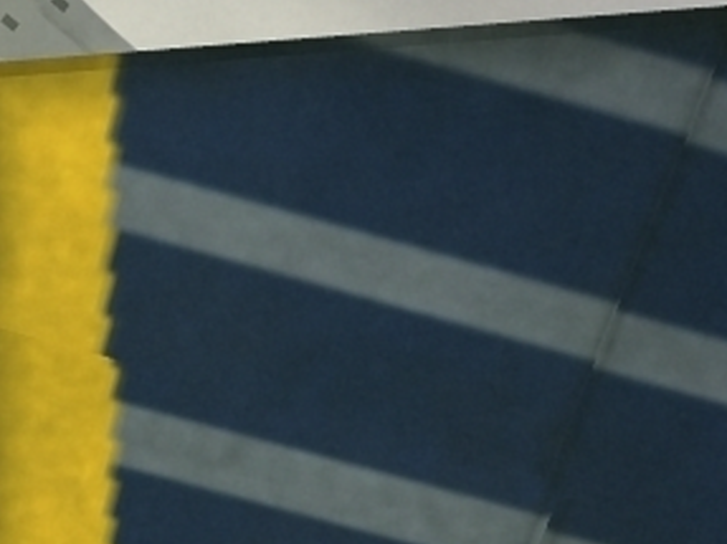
When you look at this photo, can you tell me which of the two, the surface at x=360, y=1 or the surface at x=77, y=358, is positioned farther away from the camera that took it?
=> the surface at x=360, y=1
Hey, which is nearer the camera, the surface at x=239, y=24 or the surface at x=353, y=115?
=> the surface at x=353, y=115
Camera-to-surface at x=1, y=231 range?
=> 0.169 m
What distance is the surface at x=168, y=208 from the camera at?
=> 0.169 m
Tell me how far into the scene the surface at x=13, y=203 sits, measured from the camera.
=> 0.168 m
Could you tell me how far apart the surface at x=353, y=115 and the surface at x=360, y=1 really are?
=> 0.703 m
Q: distance between the surface at x=1, y=231 and the surface at x=13, y=203?
=> 0.003 m
